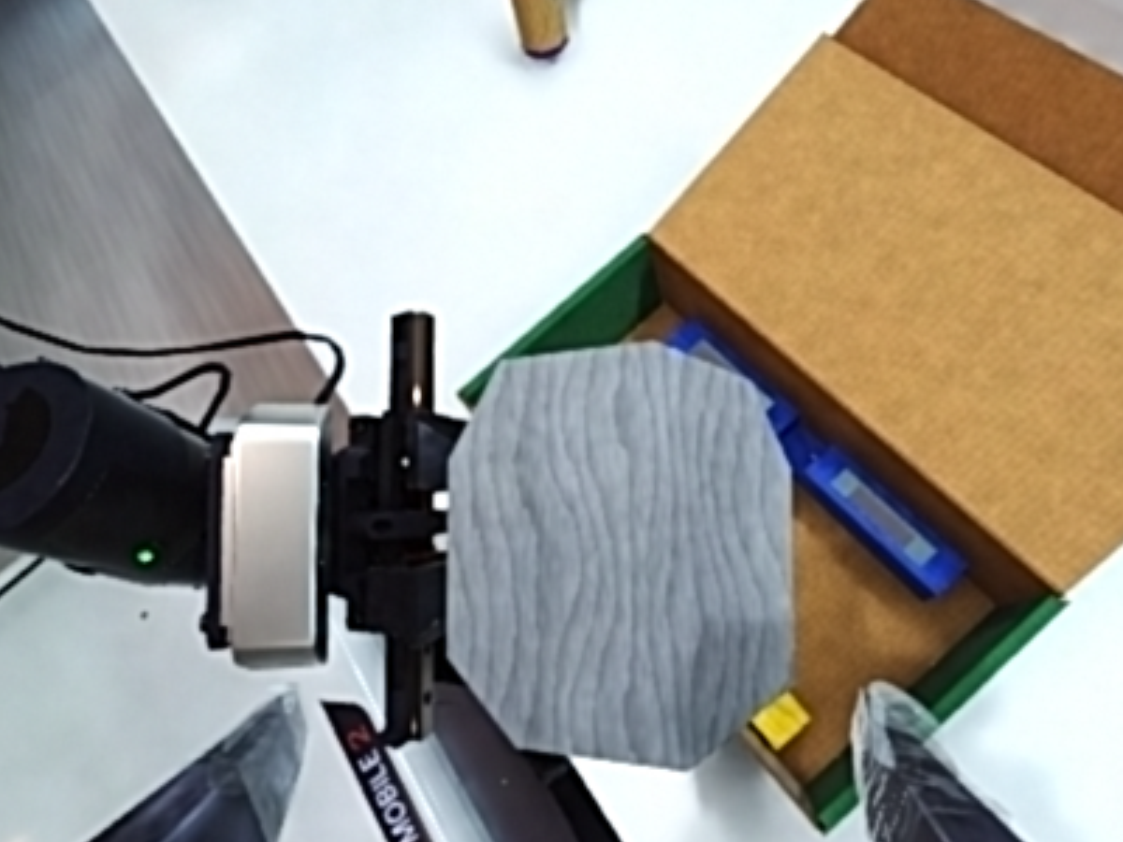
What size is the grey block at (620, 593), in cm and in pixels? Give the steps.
Actual span ≈ 8.9 cm
Endpoints: (620, 345), (620, 762)
Span in the image = 762 - 345 = 417 px
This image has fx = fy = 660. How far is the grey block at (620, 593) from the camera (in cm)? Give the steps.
Depth = focal length × actual span / span in the image = 660 × 8.9 / 417 = 14.1 cm
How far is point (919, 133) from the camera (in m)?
0.370
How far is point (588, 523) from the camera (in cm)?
14.2
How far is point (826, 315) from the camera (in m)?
0.377
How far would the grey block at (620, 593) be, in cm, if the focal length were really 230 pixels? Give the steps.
Depth = focal length × actual span / span in the image = 230 × 8.9 / 417 = 4.9 cm
